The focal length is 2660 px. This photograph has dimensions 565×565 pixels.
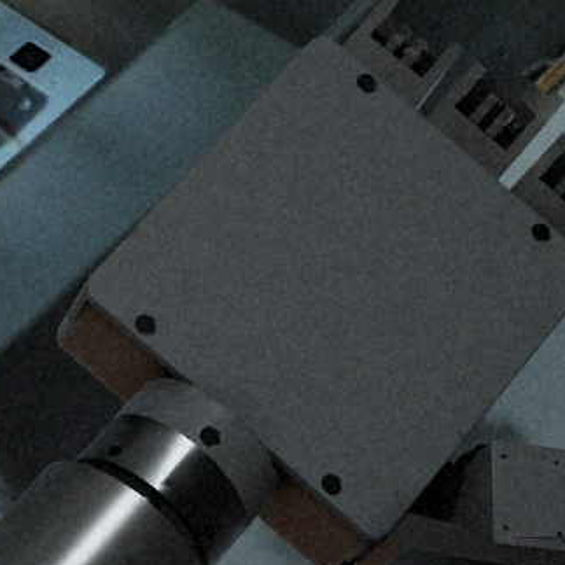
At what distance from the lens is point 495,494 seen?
64.2 centimetres

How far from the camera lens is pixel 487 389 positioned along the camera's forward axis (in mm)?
661

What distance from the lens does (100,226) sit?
0.785 metres

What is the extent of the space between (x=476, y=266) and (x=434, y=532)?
77 mm

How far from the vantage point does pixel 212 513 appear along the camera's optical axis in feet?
2.052

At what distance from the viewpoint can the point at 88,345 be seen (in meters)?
0.657

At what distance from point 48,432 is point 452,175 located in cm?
17.8

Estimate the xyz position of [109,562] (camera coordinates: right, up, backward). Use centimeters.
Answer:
(-3.9, -6.4, -60.4)

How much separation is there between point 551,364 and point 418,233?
19.4 centimetres

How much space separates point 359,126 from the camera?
680mm

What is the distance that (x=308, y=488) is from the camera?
63.8 cm

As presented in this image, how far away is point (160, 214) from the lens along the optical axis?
0.653 m

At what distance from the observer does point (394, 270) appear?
666mm

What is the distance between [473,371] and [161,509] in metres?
0.085

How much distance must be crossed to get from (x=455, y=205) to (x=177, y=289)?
0.080m

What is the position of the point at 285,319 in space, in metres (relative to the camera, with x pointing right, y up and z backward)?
(0.001, -0.009, -0.652)

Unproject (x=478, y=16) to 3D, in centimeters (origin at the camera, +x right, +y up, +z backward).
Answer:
(6.3, 8.6, -86.6)

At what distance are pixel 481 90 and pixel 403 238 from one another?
6.2cm
